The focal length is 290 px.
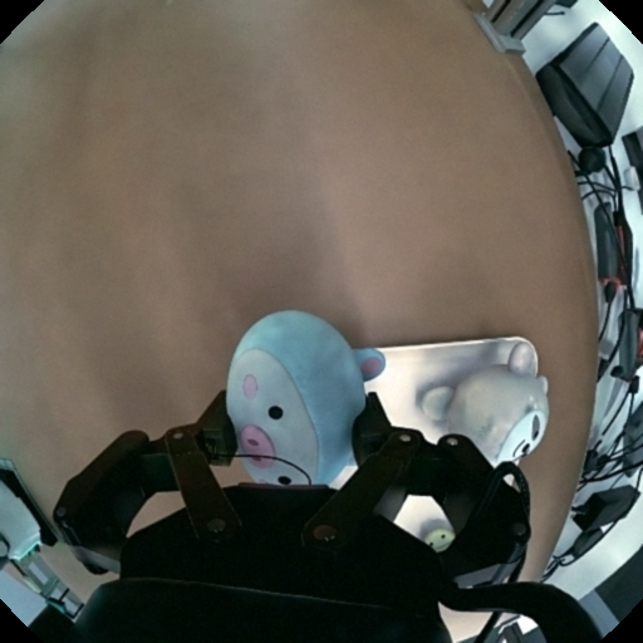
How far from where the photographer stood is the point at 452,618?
32.2cm

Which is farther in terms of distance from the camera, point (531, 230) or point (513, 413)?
point (531, 230)

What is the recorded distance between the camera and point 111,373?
0.240 m

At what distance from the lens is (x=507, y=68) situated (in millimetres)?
195

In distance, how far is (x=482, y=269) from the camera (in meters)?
0.229

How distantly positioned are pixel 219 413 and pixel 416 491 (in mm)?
95

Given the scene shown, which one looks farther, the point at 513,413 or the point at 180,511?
the point at 513,413

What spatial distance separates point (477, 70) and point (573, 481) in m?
0.552

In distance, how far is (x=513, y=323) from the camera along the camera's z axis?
0.776 ft

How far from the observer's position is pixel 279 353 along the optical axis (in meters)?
0.120

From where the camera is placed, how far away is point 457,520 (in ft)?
0.253

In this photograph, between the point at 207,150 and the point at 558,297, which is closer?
the point at 207,150

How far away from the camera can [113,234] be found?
22.1cm

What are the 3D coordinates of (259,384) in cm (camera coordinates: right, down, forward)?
(-2.6, 2.6, 11.6)

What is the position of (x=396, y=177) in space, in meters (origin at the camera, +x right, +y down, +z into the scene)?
(0.062, -0.120, 0.218)

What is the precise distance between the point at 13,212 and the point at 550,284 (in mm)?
650

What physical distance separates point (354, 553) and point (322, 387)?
71 millimetres
